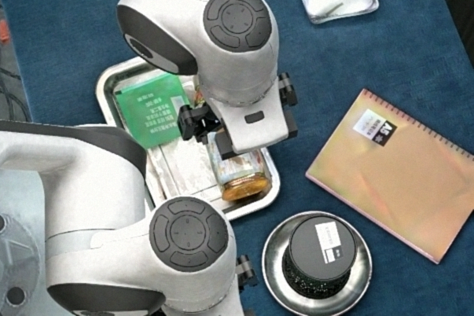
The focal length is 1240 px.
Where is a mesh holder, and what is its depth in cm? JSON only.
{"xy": [323, 242], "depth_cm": 149.3}
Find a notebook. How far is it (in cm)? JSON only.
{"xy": [434, 203], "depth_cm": 159.4}
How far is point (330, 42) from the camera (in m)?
1.691
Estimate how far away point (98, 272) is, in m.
1.114
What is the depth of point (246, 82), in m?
1.299
